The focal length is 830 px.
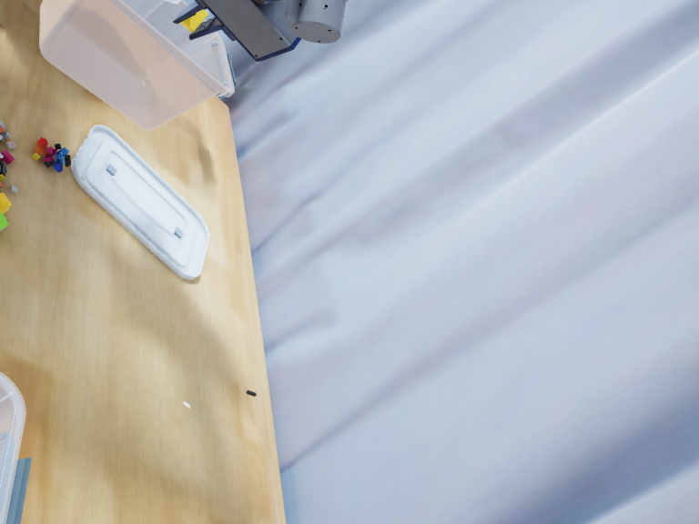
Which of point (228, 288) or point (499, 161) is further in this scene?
point (228, 288)

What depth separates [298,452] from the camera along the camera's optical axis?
45.95 inches

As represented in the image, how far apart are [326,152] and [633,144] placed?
1.942ft

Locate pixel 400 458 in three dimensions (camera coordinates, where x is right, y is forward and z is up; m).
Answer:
(0.064, 1.051, -0.250)

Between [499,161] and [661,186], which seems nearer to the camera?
[661,186]

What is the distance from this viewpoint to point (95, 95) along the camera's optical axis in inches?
52.36

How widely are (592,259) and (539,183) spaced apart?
0.422 feet

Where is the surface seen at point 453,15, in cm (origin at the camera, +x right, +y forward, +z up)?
(17.5, 139.3, 41.4)

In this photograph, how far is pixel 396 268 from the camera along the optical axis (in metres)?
1.229

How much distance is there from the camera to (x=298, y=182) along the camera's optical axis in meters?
1.485

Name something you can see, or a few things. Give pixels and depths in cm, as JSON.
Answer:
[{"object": "white box lid", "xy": [103, 175], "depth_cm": 121.1}]

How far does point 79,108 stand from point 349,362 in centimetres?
56.7

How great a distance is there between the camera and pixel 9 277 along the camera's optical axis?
36.72 inches

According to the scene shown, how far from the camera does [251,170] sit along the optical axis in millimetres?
1628

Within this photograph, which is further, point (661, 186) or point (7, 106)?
point (7, 106)

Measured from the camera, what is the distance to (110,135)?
50.96 inches

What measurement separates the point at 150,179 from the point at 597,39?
27.85 inches

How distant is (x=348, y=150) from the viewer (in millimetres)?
1403
